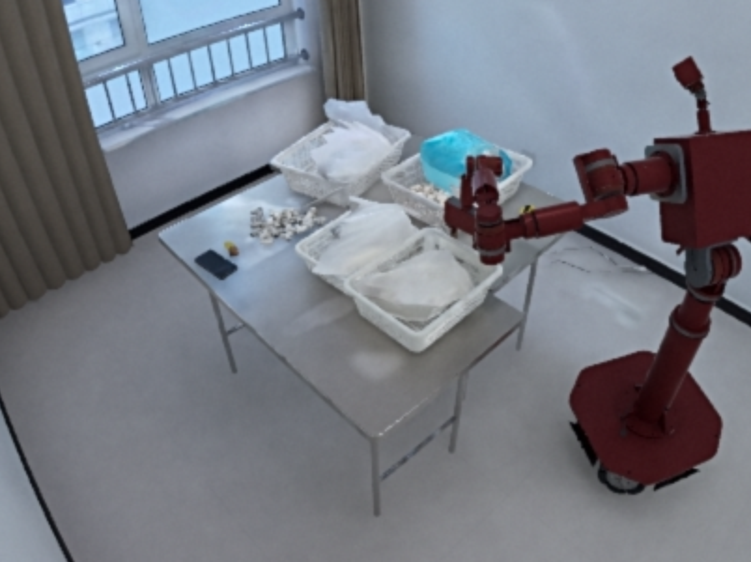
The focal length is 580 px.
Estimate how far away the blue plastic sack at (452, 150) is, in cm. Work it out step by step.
True span ≈ 24.0 cm
Endpoints: (427, 180), (468, 132)
Span in pixels = √((468 - 427)² + (180 - 132)²) = 63 px
Depth = focal length × true span / span in pixels = 580 × 24.0 / 63 = 221.0 cm
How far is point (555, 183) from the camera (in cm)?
311.1
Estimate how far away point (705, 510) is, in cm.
171.4
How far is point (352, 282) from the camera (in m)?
1.655
